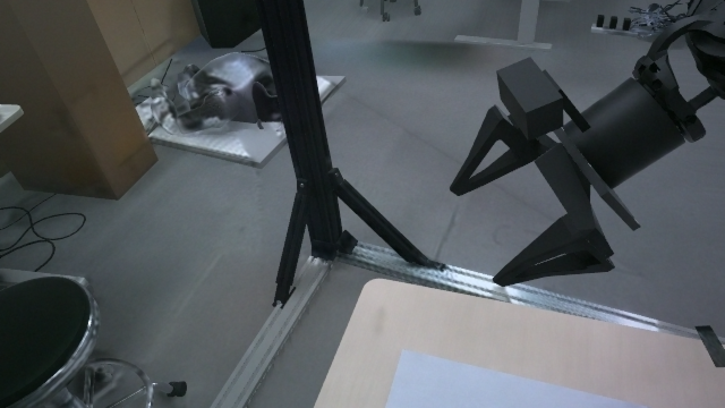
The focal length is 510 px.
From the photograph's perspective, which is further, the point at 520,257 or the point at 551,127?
the point at 520,257

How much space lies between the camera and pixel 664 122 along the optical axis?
0.319 meters

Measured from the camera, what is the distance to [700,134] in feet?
1.058

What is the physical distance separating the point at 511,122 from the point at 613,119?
8.6 centimetres

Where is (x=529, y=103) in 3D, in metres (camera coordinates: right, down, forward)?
(0.096, -0.057, 0.289)

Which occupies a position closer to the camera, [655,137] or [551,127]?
[551,127]

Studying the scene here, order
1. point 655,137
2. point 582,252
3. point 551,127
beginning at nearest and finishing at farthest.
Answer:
point 551,127
point 655,137
point 582,252

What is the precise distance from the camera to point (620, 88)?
33.9cm

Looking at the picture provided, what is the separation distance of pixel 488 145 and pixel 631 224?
0.384 ft

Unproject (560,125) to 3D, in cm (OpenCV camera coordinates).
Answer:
(11.7, -4.7, 30.0)

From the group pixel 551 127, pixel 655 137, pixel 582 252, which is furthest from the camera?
pixel 582 252

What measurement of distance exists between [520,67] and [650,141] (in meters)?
0.100

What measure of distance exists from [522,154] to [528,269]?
0.102 metres

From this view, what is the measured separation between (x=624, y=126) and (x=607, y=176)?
3.4 centimetres

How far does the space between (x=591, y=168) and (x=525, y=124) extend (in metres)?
0.065

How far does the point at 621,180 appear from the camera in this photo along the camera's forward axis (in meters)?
0.347

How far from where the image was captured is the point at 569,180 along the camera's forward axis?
335mm

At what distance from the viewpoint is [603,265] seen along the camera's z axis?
34.7cm

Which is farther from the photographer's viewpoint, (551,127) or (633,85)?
(633,85)

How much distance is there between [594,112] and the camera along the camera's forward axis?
343 millimetres

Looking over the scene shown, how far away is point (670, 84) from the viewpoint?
306mm

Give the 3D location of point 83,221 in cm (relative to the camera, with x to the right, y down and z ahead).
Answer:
(-104.7, 6.6, 189.4)

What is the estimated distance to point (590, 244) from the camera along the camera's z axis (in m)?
0.320
